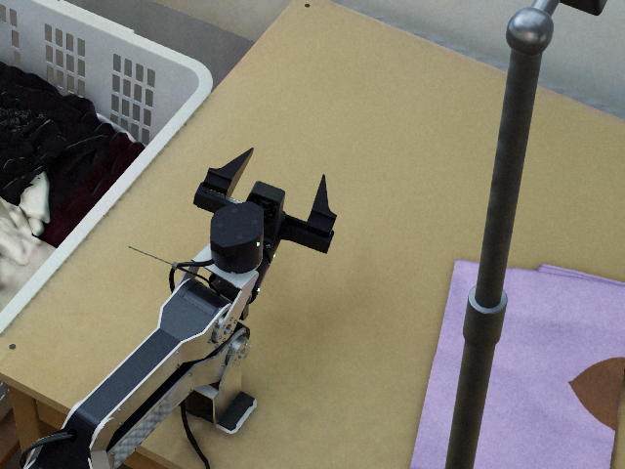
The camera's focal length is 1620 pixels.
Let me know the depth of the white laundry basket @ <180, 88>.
2.28 metres.
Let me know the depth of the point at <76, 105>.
2.37 metres.
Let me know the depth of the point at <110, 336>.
1.95 metres.
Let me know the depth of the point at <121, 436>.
1.71 metres.
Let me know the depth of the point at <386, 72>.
2.26 metres.
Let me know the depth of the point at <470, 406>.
1.45 metres.
